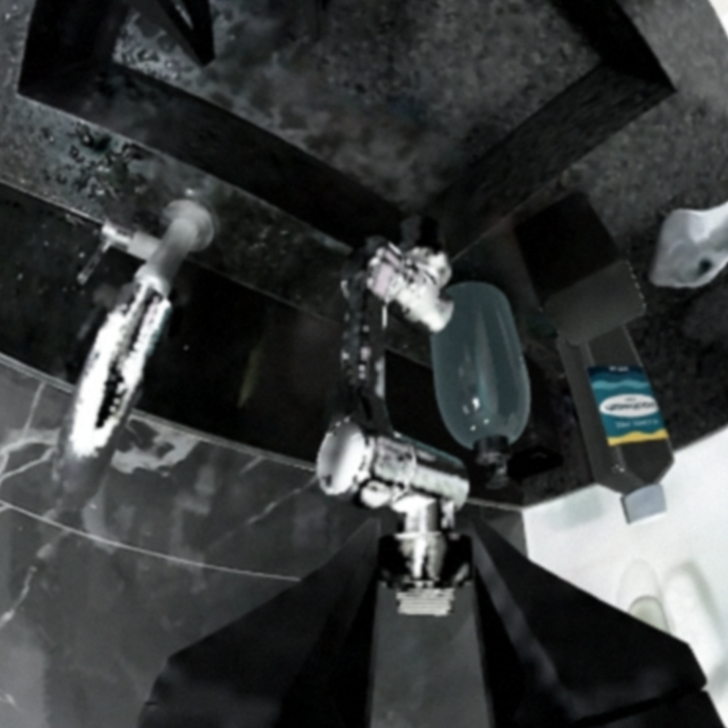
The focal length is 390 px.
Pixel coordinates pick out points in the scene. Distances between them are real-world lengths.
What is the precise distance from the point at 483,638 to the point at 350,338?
8.8 centimetres

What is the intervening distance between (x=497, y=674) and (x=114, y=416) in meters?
0.12

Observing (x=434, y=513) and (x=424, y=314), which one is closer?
(x=434, y=513)

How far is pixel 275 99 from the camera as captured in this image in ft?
0.96

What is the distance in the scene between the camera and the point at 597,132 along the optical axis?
0.696 feet

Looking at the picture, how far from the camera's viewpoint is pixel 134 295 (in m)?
0.09

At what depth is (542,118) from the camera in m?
0.27

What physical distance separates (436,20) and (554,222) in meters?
0.20

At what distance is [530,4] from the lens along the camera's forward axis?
0.648 ft

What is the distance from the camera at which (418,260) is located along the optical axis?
0.14 metres

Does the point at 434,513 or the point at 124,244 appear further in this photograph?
the point at 124,244

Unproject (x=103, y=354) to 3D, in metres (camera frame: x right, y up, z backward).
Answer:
(-0.068, 0.003, -0.085)

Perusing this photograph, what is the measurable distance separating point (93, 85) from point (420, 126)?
30.5 cm

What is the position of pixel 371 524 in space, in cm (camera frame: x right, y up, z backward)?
(0.1, -4.3, -9.6)

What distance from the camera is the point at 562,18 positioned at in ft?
0.66

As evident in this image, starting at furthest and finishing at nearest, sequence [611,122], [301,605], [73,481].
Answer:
1. [611,122]
2. [73,481]
3. [301,605]

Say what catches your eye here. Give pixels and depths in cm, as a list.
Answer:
- chrome faucet extender [371,479]: 8.2 cm
- soap dispenser bottle [481,362]: 27.3 cm
- mouthwash bottle [601,362]: 32.1 cm

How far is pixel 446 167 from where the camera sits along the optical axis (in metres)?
0.34
